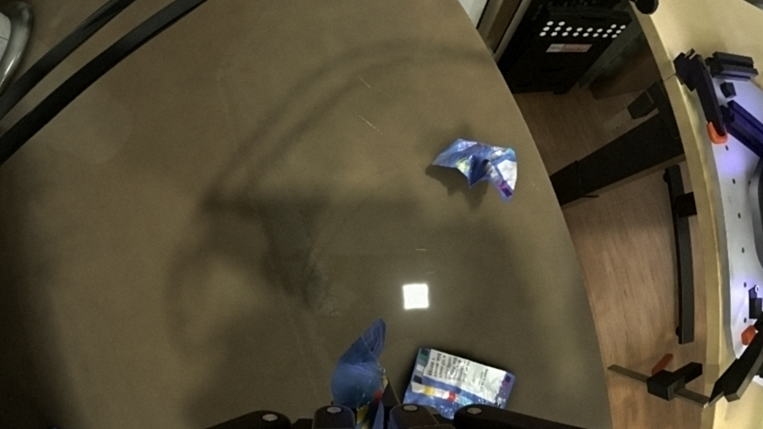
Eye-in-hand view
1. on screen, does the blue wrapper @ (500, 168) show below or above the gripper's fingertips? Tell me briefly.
The blue wrapper @ (500, 168) appears above the gripper's fingertips in the picture.
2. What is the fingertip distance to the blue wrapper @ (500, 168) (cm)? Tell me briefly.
Around 16.1 cm, I'd say.
